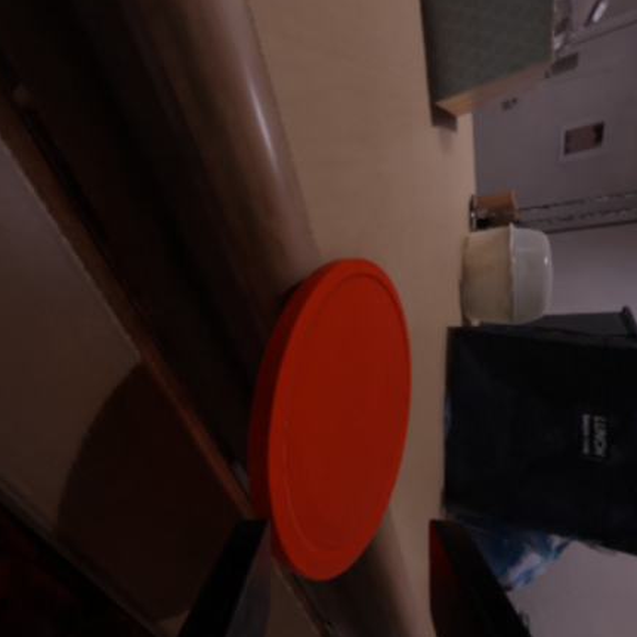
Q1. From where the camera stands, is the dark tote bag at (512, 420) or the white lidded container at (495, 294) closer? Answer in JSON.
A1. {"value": "dark tote bag"}

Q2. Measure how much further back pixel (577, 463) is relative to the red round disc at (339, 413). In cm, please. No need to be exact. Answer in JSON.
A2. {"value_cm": 18}

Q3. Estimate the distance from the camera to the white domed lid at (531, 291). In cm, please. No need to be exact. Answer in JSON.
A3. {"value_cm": 47}

